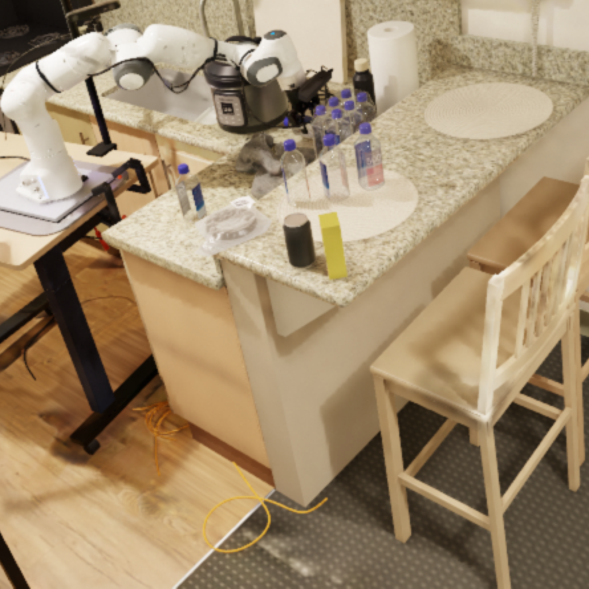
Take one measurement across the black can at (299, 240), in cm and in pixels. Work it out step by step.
Physical size ≈ 13.0 cm
Opposite edges: (294, 213), (304, 267)
Size in pixels = √((304 − 294)² + (267 − 213)²) = 55 px
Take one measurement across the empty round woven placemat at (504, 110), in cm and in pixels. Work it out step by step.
Physical size ≈ 36.7 cm
Opposite edges: (426, 110), (553, 110)
Size in pixels = 553 − 426 = 127 px
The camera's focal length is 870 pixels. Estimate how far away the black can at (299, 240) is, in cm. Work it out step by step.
Depth = focal length × physical size / size in pixels = 870 × 13.0 / 55 = 205.6 cm
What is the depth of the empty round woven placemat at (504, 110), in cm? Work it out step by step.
Depth = focal length × physical size / size in pixels = 870 × 36.7 / 127 = 251.4 cm
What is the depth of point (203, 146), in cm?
300.0
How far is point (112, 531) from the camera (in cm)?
276.4
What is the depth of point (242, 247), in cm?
219.0
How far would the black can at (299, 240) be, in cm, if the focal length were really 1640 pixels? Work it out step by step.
Depth = focal length × physical size / size in pixels = 1640 × 13.0 / 55 = 387.6 cm
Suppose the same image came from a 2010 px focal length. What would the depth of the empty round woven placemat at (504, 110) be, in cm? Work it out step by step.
Depth = focal length × physical size / size in pixels = 2010 × 36.7 / 127 = 580.8 cm
